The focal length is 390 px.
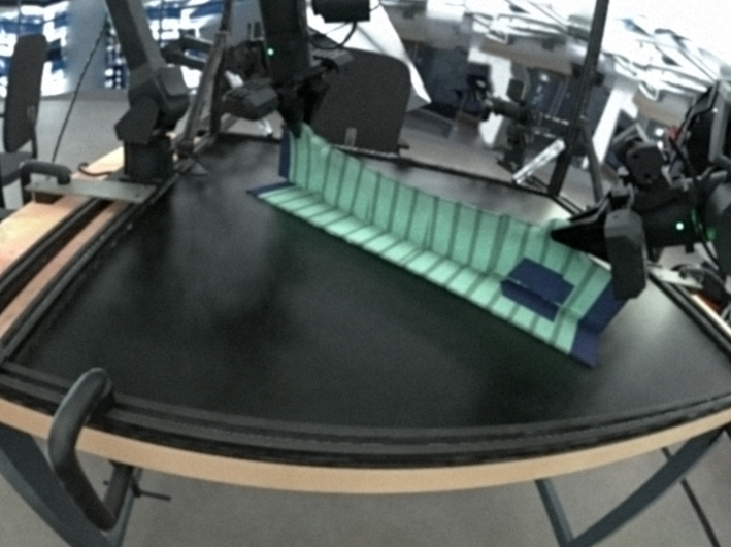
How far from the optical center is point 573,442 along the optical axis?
241 mm

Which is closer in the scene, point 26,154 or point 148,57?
point 148,57

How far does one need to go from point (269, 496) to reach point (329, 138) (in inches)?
57.19

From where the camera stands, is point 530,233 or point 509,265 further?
point 509,265

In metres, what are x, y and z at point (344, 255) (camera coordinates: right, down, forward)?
(-0.023, -0.020, 0.430)

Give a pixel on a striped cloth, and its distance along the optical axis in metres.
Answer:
(553, 301), 0.410 metres

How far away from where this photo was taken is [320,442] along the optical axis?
0.20m

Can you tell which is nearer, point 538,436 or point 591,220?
point 538,436

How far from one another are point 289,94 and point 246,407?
355 mm

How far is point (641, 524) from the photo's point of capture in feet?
3.17

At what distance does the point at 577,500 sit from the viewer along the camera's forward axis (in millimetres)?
1065

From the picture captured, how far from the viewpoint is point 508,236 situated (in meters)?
0.41

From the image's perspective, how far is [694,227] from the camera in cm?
24.1

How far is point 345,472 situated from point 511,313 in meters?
0.25

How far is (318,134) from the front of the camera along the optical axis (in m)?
1.66

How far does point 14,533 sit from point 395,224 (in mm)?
1173

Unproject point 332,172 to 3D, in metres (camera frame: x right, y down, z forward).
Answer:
(-0.043, -0.136, 0.505)

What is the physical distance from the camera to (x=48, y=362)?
19.9cm
